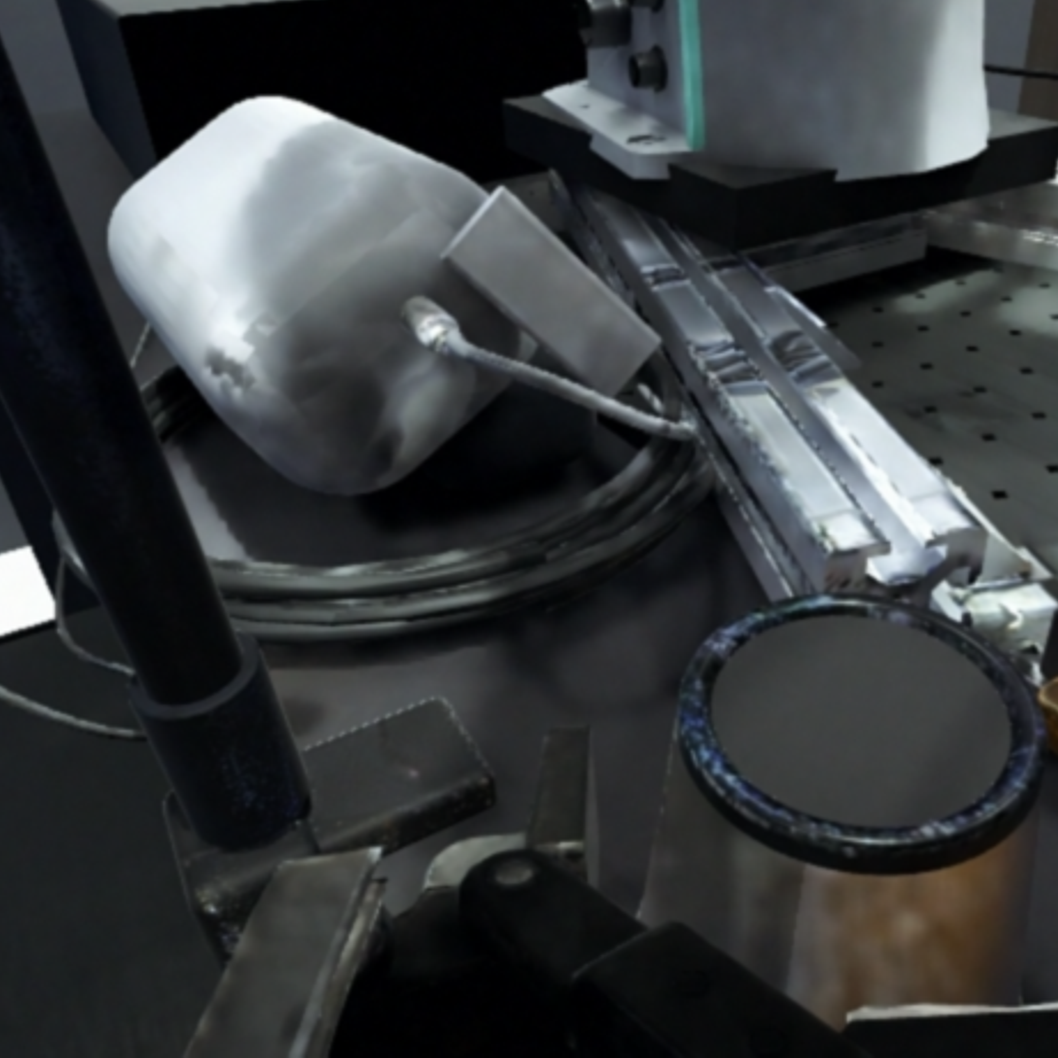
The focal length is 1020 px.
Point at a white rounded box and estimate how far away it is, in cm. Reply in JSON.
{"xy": [278, 228], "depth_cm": 26.6}
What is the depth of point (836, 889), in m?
0.13
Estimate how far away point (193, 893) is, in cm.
19.4
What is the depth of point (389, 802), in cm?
21.3
